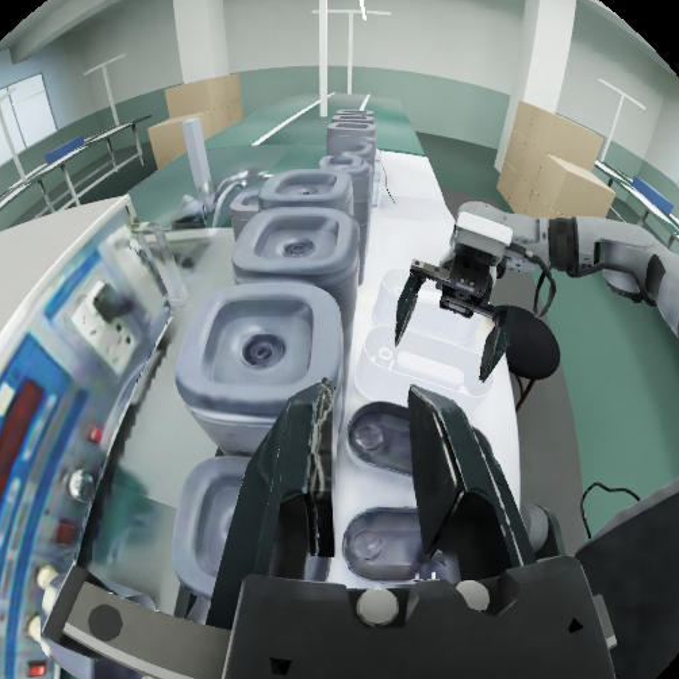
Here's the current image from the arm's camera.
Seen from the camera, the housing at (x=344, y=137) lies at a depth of 42.5 cm.
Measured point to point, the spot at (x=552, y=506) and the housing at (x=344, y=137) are 140.2 cm apart.
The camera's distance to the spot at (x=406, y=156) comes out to 111.5 cm.
